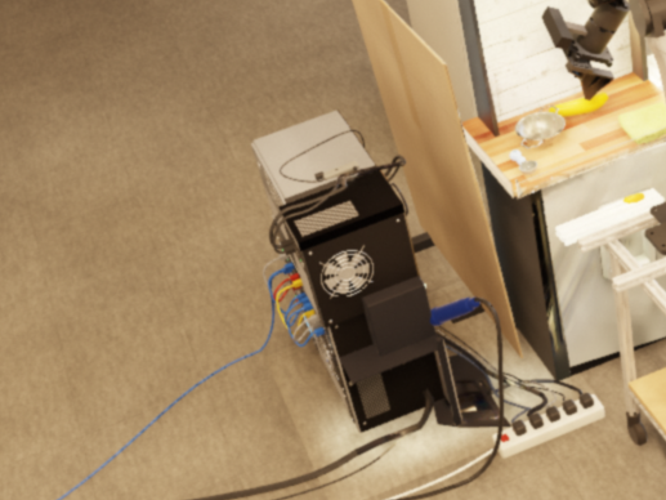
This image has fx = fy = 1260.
distance from the silver metal bowl at (x=544, y=126) to point (x=317, y=160) is roughly 0.46 m
The distance between the lens and the silver metal bowl at (x=544, y=126) is 2.48 m.
The camera sees point (x=586, y=289) at a depth of 2.53 m.
From the lens, point (x=86, y=357) is about 3.08 m away.
Between point (x=294, y=133) and point (x=39, y=230), the distance is 1.21 m.
